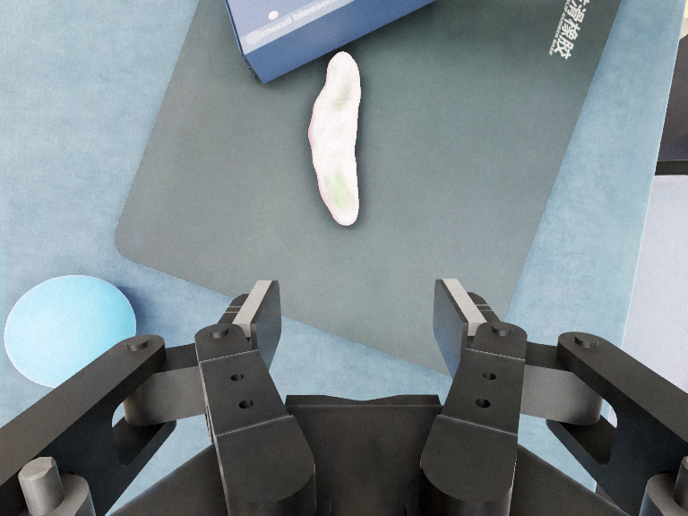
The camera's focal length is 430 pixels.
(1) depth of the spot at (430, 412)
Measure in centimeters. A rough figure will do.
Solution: 8 cm
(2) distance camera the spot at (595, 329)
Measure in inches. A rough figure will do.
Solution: 11 in
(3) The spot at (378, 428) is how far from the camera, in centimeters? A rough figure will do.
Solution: 8 cm
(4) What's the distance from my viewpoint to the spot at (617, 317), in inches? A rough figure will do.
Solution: 11 in
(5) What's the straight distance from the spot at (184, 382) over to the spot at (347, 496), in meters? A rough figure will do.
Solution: 0.06 m
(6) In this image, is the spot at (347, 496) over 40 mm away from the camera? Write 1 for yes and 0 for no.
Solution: 1
